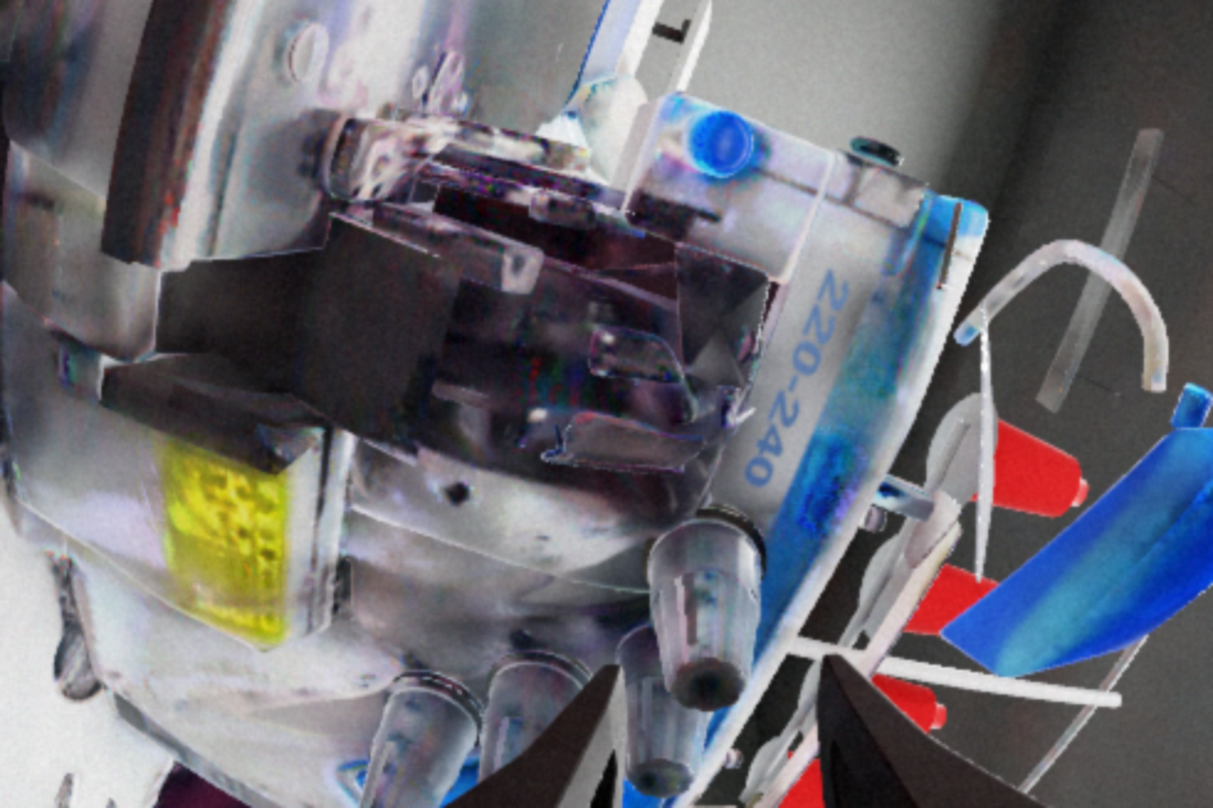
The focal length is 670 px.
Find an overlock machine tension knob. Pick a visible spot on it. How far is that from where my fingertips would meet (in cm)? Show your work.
Where the fingertips would meet: at (721, 688), depth ~ 10.5 cm
Overlock machine tension knob: at (697, 665), depth ~ 10.8 cm
Ahead = object depth - fingertip depth = 10.8 - 10.5 = 0.3 cm
Right of the fingertips ~ -0.4 cm
Down from the fingertips ~ -0.3 cm
Straight-line distance = sqrt(ahead**2 + right**2 + down**2) = sqrt(0.3**2 + (-0.4)**2 + (-0.3)**2) = 0.6 cm
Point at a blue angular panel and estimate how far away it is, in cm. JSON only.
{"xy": [1209, 483], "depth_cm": 13.3}
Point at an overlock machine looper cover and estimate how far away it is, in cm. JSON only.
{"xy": [176, 408], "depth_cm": 10.9}
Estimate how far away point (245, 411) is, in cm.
11.2
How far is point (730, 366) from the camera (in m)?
0.136
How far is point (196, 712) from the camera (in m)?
0.169
